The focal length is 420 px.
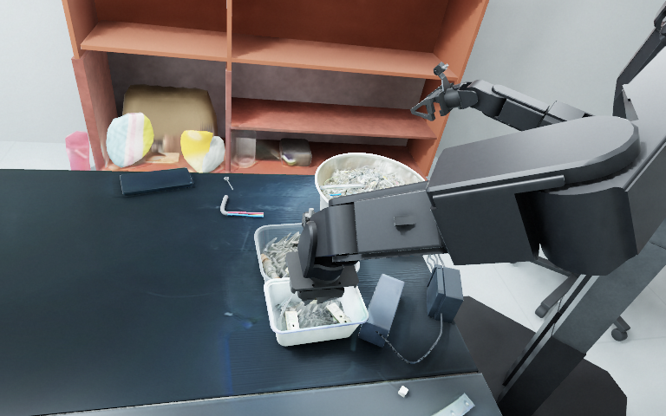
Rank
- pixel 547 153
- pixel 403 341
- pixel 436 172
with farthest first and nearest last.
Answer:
pixel 403 341 > pixel 436 172 > pixel 547 153

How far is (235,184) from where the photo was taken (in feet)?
3.489

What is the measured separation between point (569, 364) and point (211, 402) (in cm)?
83.5

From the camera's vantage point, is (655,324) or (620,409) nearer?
(620,409)

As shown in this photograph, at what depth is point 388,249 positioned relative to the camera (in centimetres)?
45.3

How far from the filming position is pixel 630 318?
1.938 metres

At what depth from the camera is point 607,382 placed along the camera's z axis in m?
1.337

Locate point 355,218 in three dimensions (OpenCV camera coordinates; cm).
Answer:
(2.6, 1.2, 48.0)

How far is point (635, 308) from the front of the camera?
6.552ft

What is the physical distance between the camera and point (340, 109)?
2417 mm

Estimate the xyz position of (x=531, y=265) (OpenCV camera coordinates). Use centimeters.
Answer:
(99.9, 29.1, 212.5)

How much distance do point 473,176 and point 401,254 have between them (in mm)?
124

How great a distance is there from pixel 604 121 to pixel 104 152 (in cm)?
217.8

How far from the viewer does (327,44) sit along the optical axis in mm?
2207

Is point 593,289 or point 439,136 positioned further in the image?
point 439,136

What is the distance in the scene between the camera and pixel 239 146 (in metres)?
2.177

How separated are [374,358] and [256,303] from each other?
23.5 centimetres
